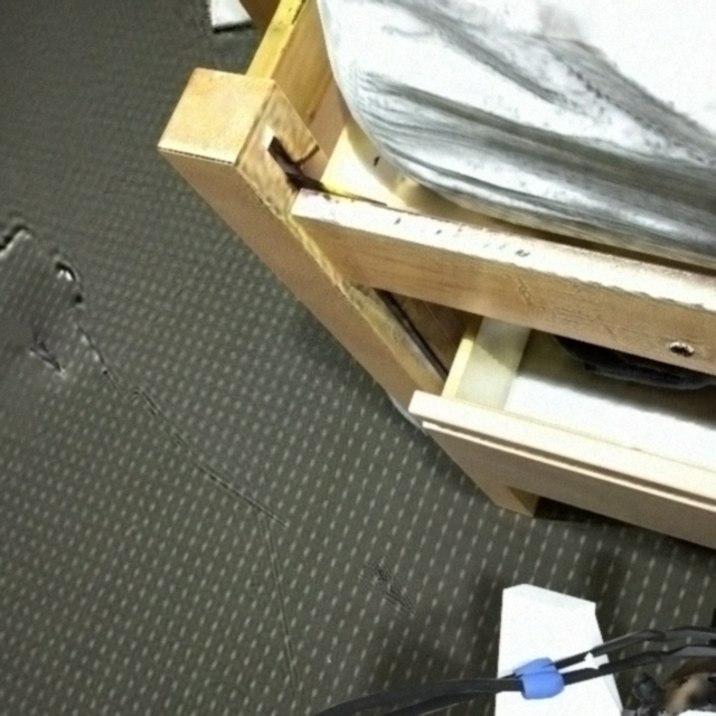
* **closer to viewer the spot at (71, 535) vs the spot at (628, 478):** spot at (628, 478)
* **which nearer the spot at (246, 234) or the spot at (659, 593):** spot at (246, 234)
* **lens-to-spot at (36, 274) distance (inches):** 79
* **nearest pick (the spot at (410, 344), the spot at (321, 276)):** spot at (321, 276)
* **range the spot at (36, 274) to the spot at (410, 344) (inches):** 52
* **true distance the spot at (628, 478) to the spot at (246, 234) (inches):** 13
